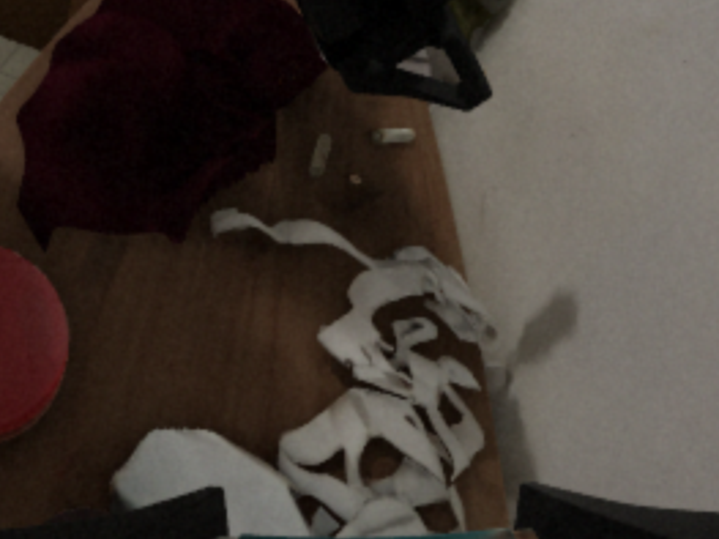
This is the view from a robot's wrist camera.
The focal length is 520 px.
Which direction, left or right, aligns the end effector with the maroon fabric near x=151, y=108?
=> Hmm, left.
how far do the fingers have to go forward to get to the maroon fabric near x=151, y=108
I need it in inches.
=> It's 11.3 inches.
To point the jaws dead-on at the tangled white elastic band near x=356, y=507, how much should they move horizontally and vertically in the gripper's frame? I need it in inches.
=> It's 0.1 inches left and 4.5 inches down.
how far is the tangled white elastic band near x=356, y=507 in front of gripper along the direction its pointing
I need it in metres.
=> 0.174 metres or so.
